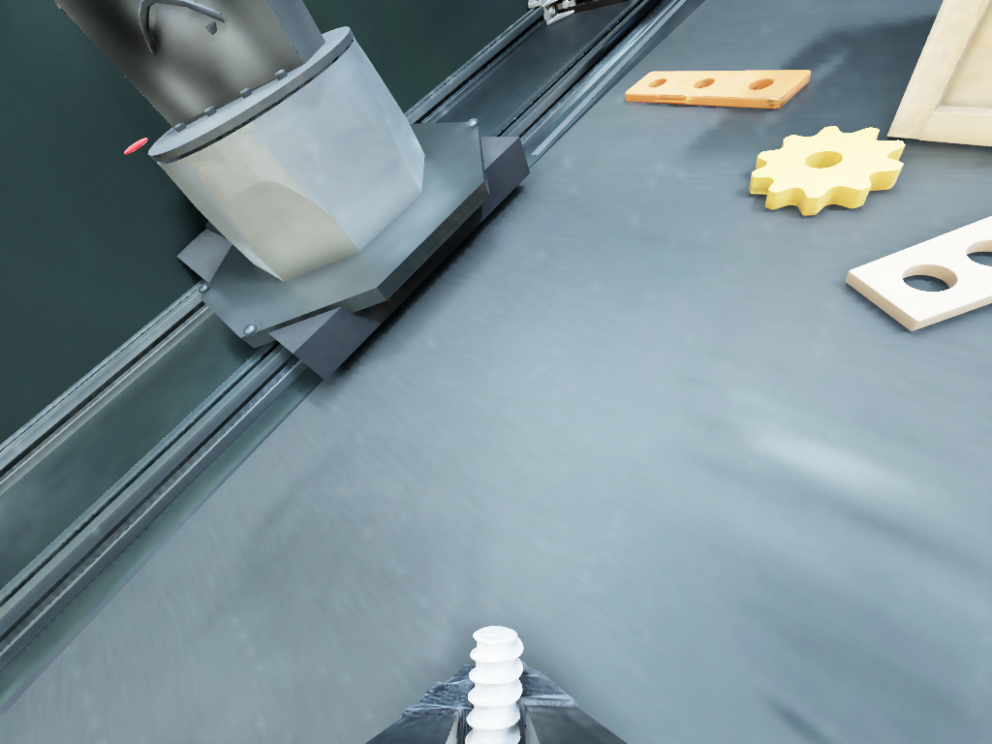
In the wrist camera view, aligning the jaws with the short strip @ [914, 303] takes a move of 13.7 cm to the right and 10.9 cm up.
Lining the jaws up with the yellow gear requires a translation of 15.1 cm to the right and 17.4 cm up.
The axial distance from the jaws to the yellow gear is 5.3 cm.
